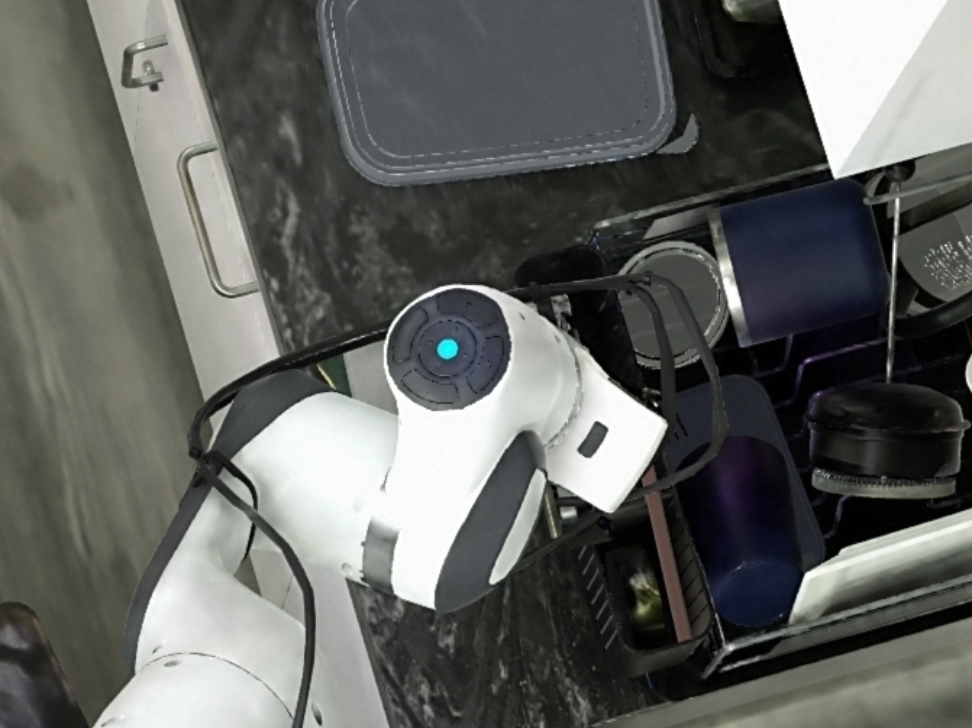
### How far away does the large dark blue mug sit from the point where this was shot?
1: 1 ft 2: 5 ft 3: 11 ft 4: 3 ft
3

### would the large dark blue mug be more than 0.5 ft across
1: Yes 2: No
2

